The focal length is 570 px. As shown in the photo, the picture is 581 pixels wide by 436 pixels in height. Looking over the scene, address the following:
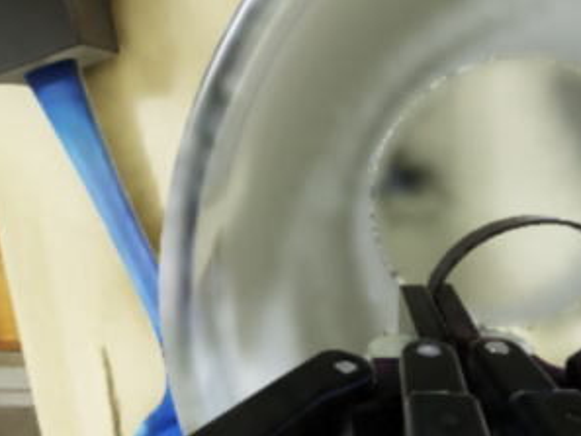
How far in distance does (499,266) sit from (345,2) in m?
0.15

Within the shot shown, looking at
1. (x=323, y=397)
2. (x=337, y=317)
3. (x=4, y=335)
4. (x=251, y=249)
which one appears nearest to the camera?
(x=323, y=397)

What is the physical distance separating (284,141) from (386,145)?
0.226 feet

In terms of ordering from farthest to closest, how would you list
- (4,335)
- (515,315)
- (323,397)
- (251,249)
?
(4,335)
(515,315)
(251,249)
(323,397)

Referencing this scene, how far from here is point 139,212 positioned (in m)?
0.27

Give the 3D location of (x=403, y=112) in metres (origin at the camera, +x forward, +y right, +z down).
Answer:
(0.257, 0.051, -0.048)

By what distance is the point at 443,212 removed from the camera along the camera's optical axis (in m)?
0.27

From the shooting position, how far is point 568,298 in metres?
0.27

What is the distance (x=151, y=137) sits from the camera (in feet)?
0.87

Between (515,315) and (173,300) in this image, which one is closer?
(173,300)

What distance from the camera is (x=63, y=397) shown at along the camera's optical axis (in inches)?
11.69

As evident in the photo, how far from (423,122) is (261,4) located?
0.15m

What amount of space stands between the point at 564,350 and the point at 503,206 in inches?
2.96

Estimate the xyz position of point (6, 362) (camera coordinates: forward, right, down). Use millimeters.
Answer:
(1309, -632, 322)

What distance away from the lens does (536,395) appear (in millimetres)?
96

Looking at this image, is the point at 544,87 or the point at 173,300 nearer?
the point at 173,300

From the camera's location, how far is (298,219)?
0.23 meters

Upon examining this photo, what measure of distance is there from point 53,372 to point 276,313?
143 mm

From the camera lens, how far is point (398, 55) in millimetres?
234

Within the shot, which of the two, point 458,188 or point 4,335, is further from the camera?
point 4,335

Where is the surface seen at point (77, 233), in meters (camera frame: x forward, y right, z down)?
(0.277, -0.101, 0.007)

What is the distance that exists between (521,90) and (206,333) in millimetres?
183

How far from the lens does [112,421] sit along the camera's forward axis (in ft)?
0.98
